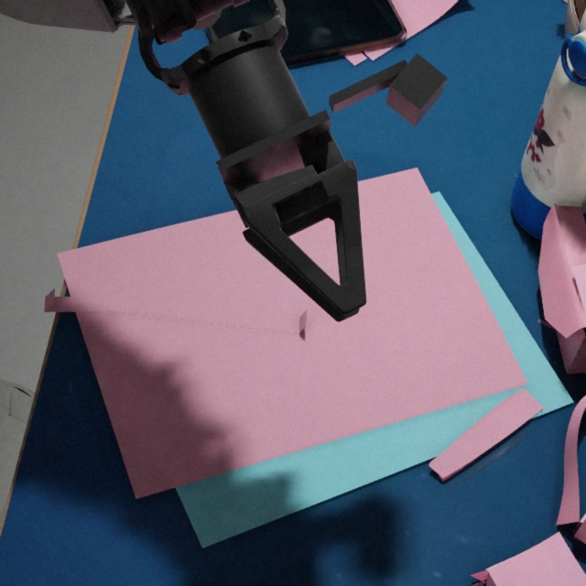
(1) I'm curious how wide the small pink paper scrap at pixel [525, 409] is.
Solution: ~2.0cm
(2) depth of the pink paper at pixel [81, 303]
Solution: ~99.2cm
